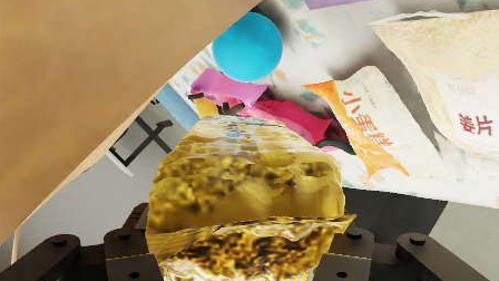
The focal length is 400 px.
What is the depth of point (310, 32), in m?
0.321
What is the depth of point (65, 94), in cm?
17.8
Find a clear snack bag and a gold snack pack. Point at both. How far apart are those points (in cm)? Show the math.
Clear snack bag: pixel (489, 66), depth ≈ 17.5 cm
Gold snack pack: pixel (253, 197), depth ≈ 11.6 cm
Difference across the image ≈ 13.9 cm
Depth difference = 17.5 - 11.6 = 5.9 cm
Straight-line distance = sqrt(difference across the image^2 + depth difference^2) = sqrt(13.9^2 + 5.9^2) = 15.1 cm
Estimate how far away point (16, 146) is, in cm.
16.8
